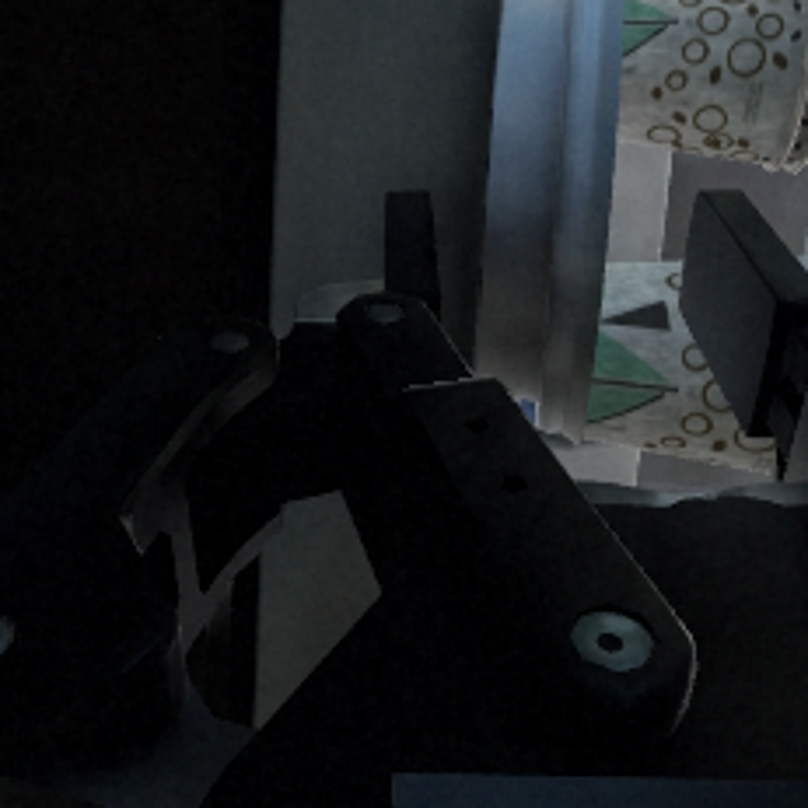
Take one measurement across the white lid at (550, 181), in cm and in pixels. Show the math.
True size ≈ 2.0 cm
Endpoints: (486, 176), (611, 186)
Apparent size = √((611 − 486)² + (186 − 176)²) = 125 px
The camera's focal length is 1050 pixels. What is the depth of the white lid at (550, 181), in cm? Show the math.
Depth = focal length × true size / apparent size = 1050 × 2.0 / 125 = 16.8 cm
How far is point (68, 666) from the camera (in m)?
0.079
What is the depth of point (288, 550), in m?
0.203
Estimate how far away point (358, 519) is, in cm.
12.8
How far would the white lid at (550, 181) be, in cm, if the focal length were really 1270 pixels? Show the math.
Depth = focal length × true size / apparent size = 1270 × 2.0 / 125 = 20.3 cm
